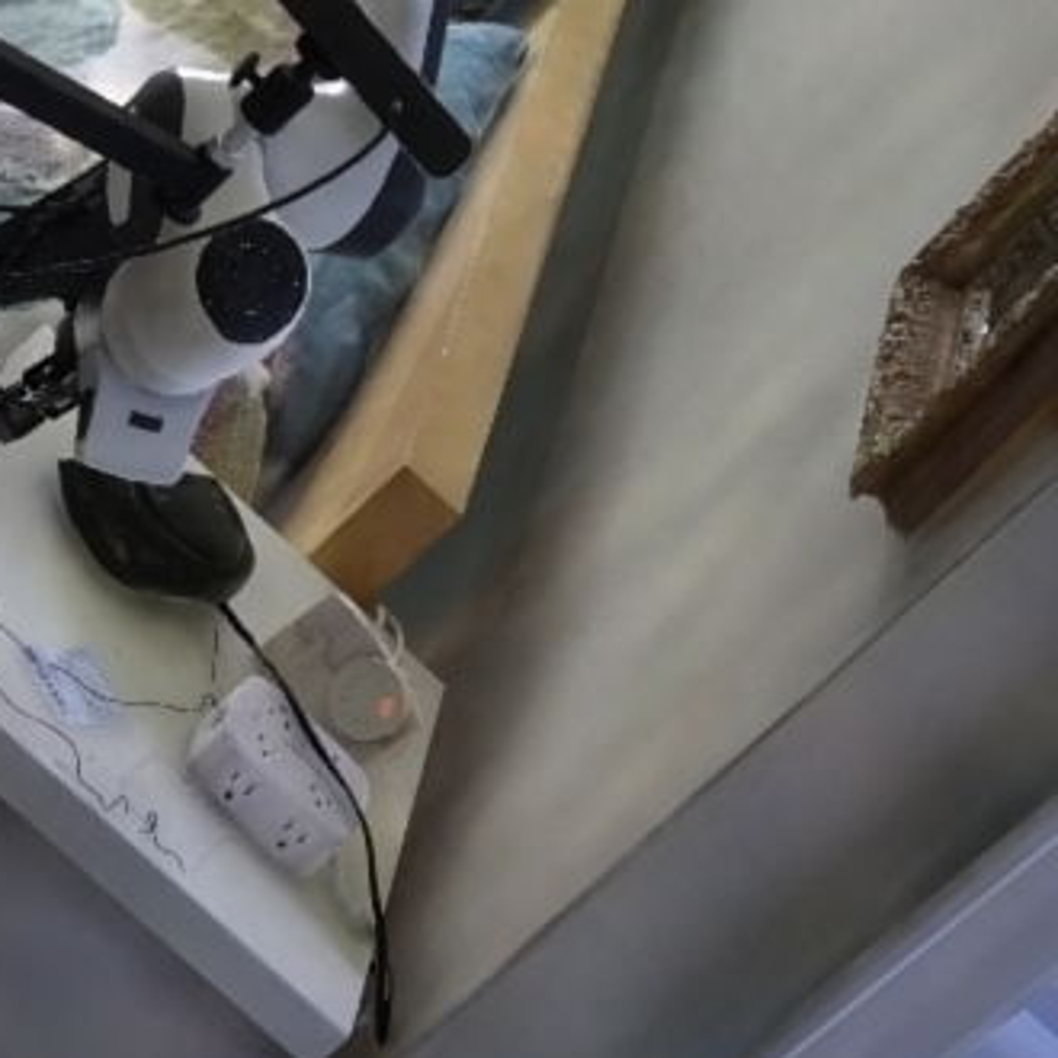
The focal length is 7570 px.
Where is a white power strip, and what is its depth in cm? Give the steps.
Pixel: (258, 777)
Opposite edges: (210, 711), (342, 844)
Span in pixels = sqrt((342 - 210)^2 + (844 - 711)^2) = 187 px
Actual span ≈ 11.9 cm
Distance from the camera = focal length * actual span / span in pixels = 7570 * 11.9 / 187 = 481.7 cm
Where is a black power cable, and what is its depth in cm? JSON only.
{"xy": [383, 973], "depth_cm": 463.3}
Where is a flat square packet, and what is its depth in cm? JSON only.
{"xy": [65, 697], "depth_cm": 454.6}
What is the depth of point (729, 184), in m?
5.525
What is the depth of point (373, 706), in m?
4.710
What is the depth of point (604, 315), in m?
5.554
